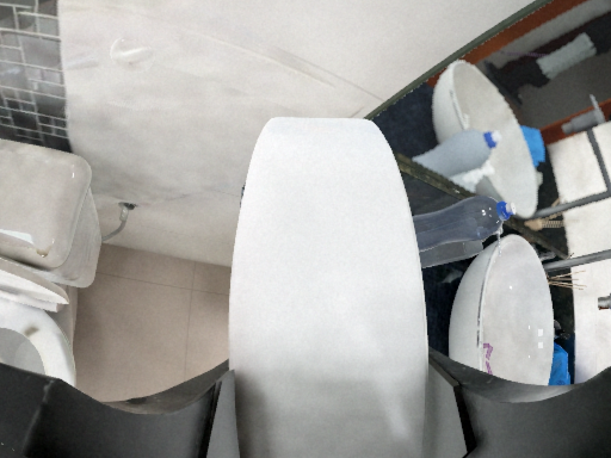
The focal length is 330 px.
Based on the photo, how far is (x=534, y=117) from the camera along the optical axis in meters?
0.287

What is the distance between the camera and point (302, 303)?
0.102 metres

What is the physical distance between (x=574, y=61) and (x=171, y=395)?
0.367 m

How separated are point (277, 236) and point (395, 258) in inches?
1.64

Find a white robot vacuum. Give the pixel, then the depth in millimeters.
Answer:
(363, 365), 95 millimeters

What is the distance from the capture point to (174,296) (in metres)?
1.110

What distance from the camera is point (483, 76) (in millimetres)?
252

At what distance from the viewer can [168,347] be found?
104.8 centimetres

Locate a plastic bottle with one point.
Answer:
(481, 222)

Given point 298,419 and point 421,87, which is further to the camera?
point 421,87

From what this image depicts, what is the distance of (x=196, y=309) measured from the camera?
1.138 metres

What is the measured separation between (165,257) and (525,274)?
3.774 feet

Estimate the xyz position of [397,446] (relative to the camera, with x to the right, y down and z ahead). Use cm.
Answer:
(3.0, 7.2, 8.8)

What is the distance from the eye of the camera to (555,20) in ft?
0.553

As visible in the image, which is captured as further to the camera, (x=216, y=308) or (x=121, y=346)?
(x=216, y=308)

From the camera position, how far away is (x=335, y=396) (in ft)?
0.303

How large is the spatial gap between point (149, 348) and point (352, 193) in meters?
1.142

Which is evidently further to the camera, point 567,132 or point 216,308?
point 216,308

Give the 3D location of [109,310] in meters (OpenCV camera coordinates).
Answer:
(-0.688, 0.277, 0.973)
